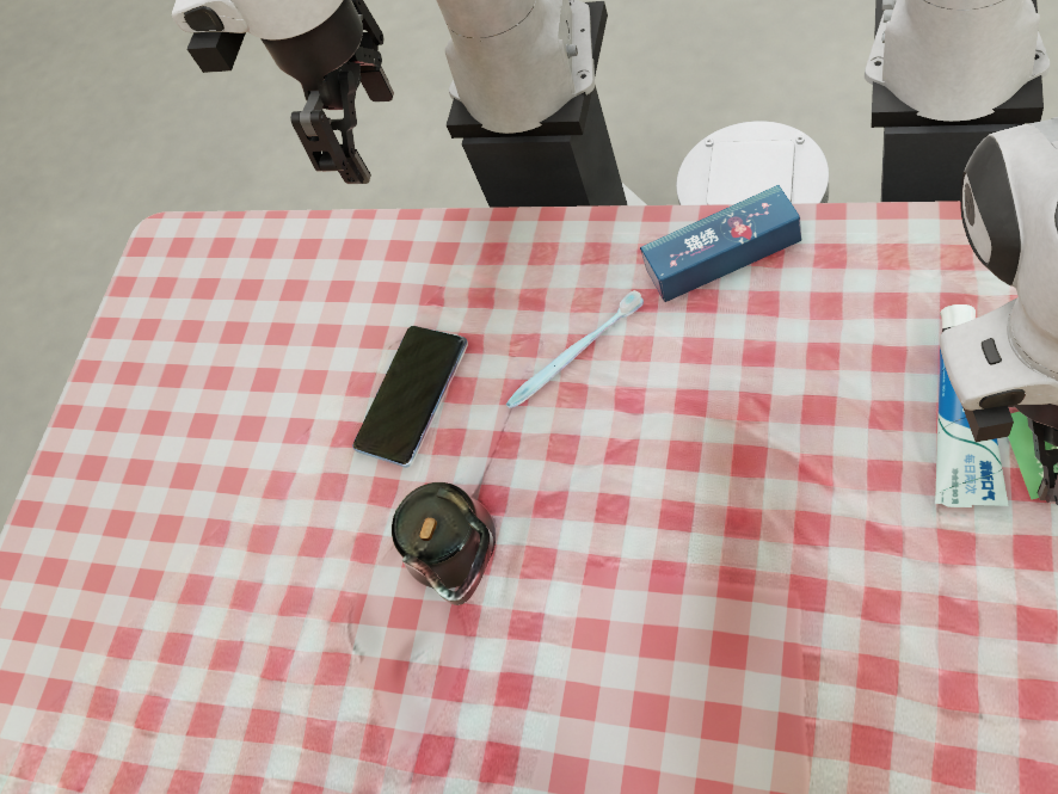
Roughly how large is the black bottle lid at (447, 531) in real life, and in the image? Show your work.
Physical span ≈ 9.8 cm
Edges: (415, 578), (471, 498)
Span in the image = √((471 - 415)² + (578 - 498)²) = 98 px
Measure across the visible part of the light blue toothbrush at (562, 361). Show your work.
Physical span ≈ 18.3 cm
Edges: (508, 408), (640, 295)
Span in the image = √((640 - 508)² + (408 - 295)²) = 174 px
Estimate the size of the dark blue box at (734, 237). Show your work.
Physical span ≈ 16.3 cm
Edges: (649, 276), (795, 210)
Span in the image = √((795 - 649)² + (276 - 210)²) = 160 px
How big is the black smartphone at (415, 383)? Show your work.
Physical span ≈ 15.7 cm
Edges: (380, 459), (439, 332)
Span in the image = √((439 - 380)² + (459 - 332)²) = 140 px
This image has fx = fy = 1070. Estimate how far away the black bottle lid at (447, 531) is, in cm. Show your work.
Distance = focal length × physical span / span in the image = 1070 × 9.8 / 98 = 107.0 cm
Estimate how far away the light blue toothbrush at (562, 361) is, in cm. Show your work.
Distance = focal length × physical span / span in the image = 1070 × 18.3 / 174 = 112.5 cm
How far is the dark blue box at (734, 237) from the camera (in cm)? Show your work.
Distance = focal length × physical span / span in the image = 1070 × 16.3 / 160 = 109.0 cm
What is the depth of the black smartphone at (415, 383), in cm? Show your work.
Distance = focal length × physical span / span in the image = 1070 × 15.7 / 140 = 120.0 cm
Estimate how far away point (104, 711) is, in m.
1.048
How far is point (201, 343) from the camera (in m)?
1.265
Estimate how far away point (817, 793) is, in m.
0.852
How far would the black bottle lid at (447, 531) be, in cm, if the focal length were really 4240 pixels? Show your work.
Distance = focal length × physical span / span in the image = 4240 × 9.8 / 98 = 424.0 cm
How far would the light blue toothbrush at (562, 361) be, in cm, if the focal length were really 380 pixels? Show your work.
Distance = focal length × physical span / span in the image = 380 × 18.3 / 174 = 40.0 cm
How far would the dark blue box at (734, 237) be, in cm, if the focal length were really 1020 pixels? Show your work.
Distance = focal length × physical span / span in the image = 1020 × 16.3 / 160 = 103.9 cm
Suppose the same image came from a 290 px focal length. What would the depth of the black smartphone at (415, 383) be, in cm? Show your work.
Distance = focal length × physical span / span in the image = 290 × 15.7 / 140 = 32.5 cm
